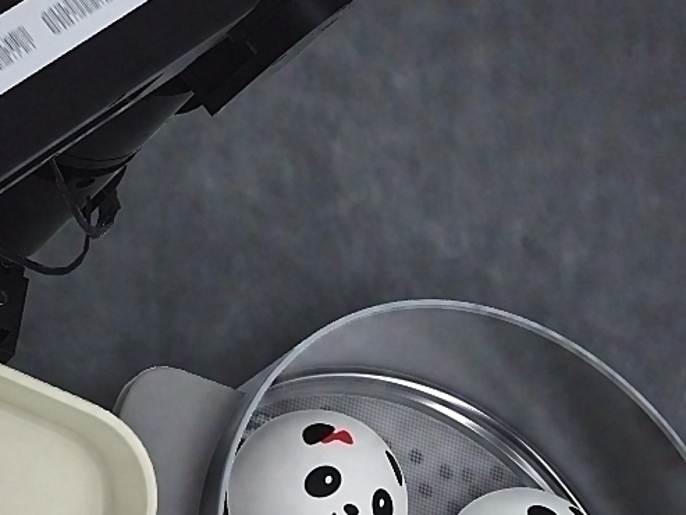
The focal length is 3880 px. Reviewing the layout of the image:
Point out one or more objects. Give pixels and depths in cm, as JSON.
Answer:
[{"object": "white panda bun", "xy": [295, 498], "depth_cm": 140.9}]

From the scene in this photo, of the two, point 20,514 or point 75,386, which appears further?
point 75,386

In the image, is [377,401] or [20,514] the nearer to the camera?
[20,514]

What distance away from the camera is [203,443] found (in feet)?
4.481

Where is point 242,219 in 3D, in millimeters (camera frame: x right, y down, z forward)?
(-39, -15, 1505)

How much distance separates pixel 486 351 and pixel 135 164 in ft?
0.500

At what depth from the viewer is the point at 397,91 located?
5.166ft

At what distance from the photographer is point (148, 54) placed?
0.980 meters

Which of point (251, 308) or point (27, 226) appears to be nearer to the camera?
point (27, 226)

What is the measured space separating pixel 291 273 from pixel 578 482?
139 millimetres

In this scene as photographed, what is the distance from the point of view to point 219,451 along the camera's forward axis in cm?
136.2

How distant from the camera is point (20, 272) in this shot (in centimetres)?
118.6

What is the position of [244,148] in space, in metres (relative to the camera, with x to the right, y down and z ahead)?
(-0.039, -0.043, 1.520)

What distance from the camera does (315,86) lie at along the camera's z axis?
155.2 centimetres

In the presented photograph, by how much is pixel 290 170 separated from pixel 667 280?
18.3 centimetres

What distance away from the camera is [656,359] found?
5.225ft

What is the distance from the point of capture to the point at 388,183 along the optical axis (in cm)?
155.3

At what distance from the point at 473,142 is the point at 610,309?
0.088 meters
